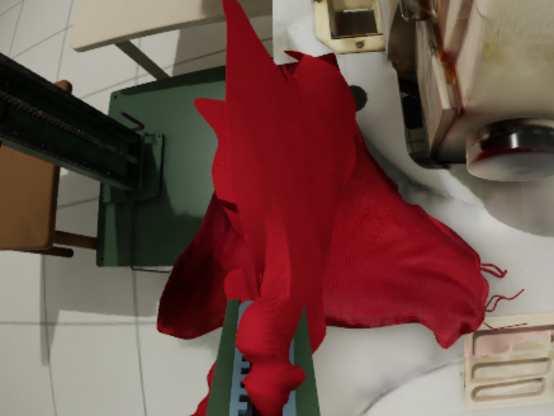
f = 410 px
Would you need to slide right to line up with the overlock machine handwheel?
Yes.
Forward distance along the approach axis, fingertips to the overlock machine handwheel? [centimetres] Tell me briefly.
I'd say 12.2 cm.
